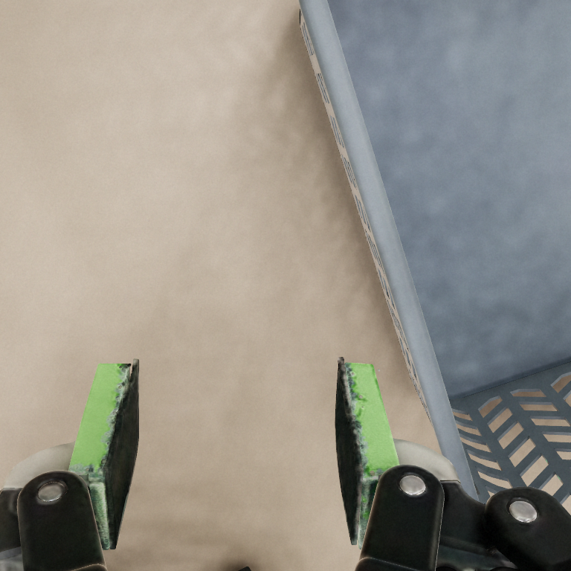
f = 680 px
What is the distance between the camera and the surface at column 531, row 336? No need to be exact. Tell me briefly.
Its depth is about 0.32m.
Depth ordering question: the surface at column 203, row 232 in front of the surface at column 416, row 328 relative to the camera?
No.
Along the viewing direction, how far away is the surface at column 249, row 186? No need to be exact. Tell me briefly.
The depth is 0.30m.
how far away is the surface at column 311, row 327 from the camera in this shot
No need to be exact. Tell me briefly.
I'd say 0.32m.
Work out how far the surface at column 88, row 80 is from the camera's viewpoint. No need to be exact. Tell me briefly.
Approximately 0.28m.
